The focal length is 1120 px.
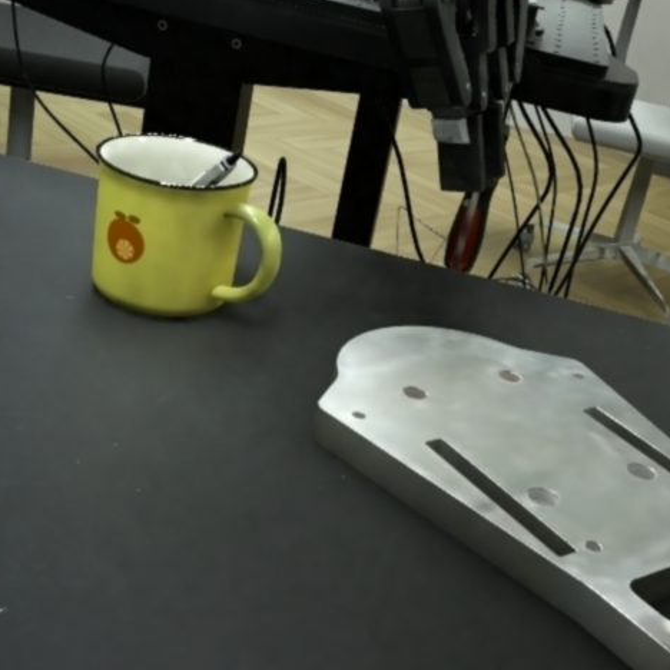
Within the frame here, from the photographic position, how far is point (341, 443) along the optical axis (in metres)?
0.56

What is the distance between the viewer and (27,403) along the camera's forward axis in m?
0.56

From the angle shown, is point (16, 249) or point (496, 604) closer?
point (496, 604)

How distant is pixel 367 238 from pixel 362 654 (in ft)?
6.14

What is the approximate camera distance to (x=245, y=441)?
56.0cm

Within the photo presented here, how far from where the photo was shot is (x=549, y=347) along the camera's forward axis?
2.411ft

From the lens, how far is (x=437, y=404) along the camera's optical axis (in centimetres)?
59.0

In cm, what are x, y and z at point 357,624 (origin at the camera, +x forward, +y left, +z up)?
(45.0, -0.9, -11.6)

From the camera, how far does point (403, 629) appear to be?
453mm

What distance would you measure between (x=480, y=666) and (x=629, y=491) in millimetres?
145

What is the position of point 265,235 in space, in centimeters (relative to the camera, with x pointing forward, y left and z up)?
(63.6, 3.9, 5.7)

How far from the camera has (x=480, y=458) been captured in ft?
1.79

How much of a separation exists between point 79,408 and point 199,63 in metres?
0.46

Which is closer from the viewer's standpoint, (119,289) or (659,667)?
(659,667)

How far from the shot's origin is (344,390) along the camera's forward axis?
0.58 m

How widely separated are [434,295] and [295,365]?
0.555ft
